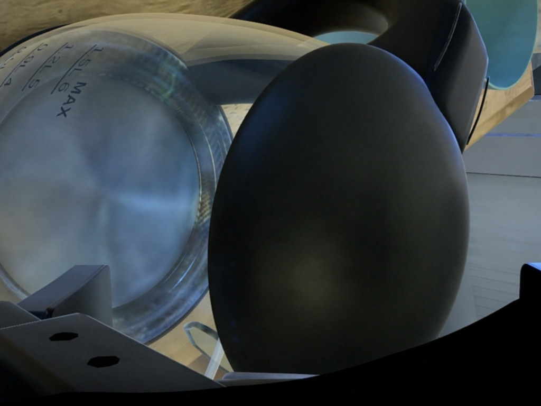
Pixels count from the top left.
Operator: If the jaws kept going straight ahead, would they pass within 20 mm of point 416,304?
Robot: No.
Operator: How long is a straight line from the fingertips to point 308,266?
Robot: 8 mm.
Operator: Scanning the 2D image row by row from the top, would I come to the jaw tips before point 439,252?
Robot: No.
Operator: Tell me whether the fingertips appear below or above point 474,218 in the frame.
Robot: Below.
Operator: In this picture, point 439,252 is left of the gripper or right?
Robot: Right.
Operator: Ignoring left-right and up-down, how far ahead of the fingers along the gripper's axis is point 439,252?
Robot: 33 mm.
